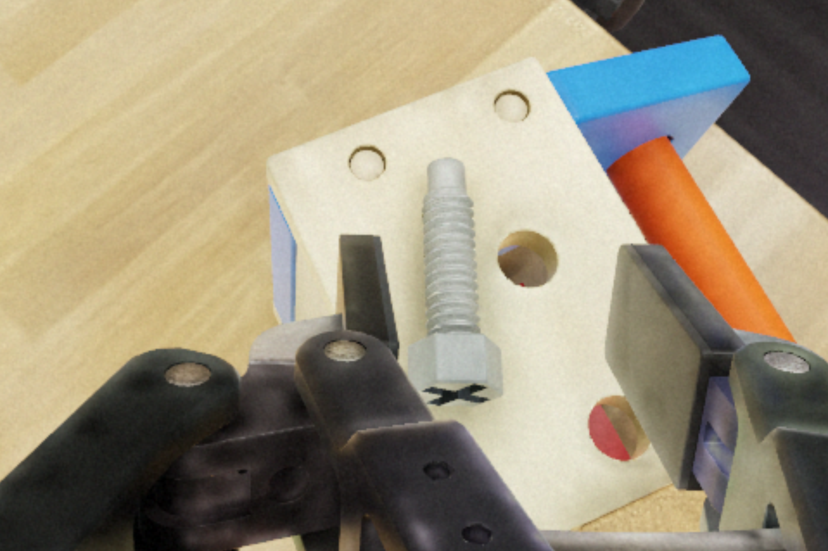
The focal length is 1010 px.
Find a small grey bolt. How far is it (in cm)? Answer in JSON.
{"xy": [446, 220], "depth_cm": 21.2}
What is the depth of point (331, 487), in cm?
11.9
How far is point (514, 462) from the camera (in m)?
0.20
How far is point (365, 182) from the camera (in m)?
0.23
